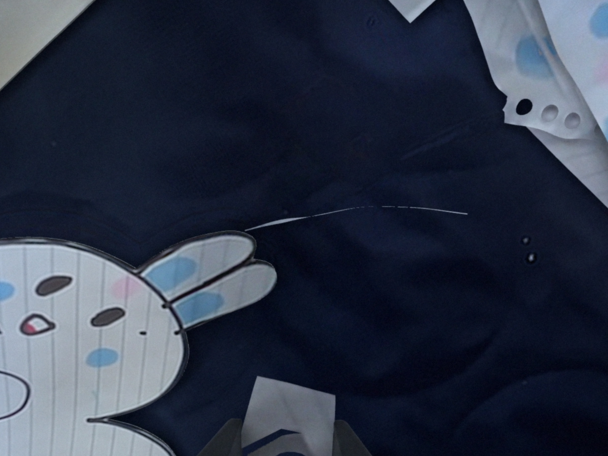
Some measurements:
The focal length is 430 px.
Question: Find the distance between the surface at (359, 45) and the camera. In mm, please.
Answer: 137 mm

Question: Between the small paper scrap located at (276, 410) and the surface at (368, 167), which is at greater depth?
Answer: the surface at (368, 167)

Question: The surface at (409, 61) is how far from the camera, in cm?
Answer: 13.8 cm

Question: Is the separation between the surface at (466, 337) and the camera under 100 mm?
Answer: no

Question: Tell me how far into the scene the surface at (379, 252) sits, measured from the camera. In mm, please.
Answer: 150 mm

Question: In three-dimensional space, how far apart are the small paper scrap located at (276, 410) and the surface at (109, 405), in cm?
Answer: 8.6 cm

